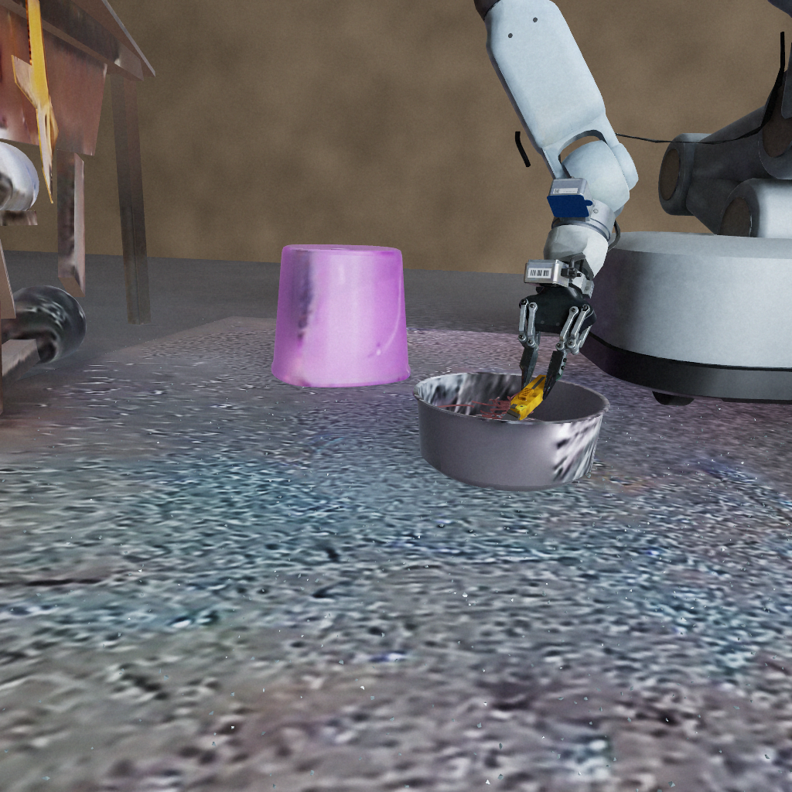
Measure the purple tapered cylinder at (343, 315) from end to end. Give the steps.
Real size ~ 22.8 cm
Edges: (276, 315), (405, 315)
Size in the image = 405 - 276 = 129 px
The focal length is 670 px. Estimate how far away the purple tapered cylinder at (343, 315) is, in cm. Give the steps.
Depth = focal length * real size / size in the image = 670 * 22.8 / 129 = 118.4 cm
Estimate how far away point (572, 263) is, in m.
0.77
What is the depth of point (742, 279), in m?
0.90
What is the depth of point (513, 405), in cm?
76.7
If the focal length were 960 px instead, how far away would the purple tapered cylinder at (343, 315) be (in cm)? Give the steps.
Depth = focal length * real size / size in the image = 960 * 22.8 / 129 = 169.7 cm
